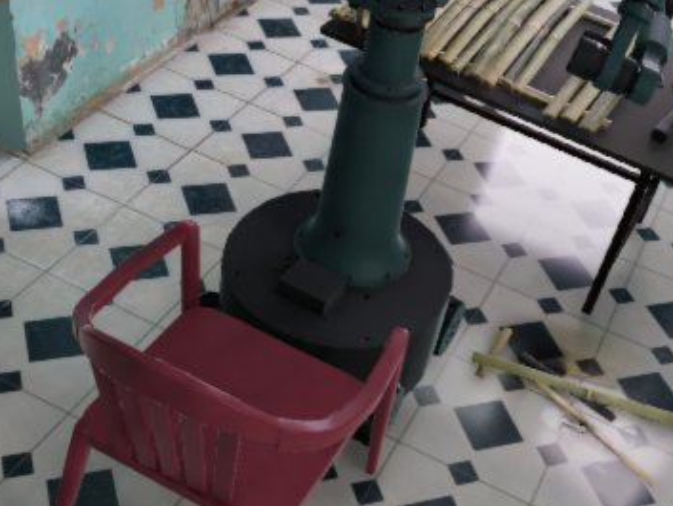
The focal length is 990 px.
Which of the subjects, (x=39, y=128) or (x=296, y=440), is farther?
(x=39, y=128)

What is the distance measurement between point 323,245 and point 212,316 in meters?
0.278

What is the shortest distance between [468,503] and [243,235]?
0.717m

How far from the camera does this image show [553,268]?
2.559 m

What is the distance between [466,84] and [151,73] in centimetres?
115.4

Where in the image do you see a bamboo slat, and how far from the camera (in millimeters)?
(466,39), 2301 millimeters

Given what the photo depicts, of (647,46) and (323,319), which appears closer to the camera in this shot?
(647,46)

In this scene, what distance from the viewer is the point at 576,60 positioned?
1.527m

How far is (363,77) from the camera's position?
1.781 metres

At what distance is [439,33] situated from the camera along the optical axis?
7.601ft

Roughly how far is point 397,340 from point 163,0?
166.5 cm

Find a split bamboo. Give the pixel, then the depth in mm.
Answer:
(506, 20), 2394 mm

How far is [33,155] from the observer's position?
260.8 centimetres

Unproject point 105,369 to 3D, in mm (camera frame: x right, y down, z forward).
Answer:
(-325, 165, 1403)

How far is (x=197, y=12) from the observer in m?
3.116

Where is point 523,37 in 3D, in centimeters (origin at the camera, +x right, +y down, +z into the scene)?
(44.1, -50.7, 233.1)

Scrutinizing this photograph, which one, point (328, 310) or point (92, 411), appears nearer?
point (92, 411)

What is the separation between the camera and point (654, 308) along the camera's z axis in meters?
2.493

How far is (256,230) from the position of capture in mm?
2094

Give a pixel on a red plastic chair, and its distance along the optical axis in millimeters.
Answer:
(235, 443), 1408 millimeters
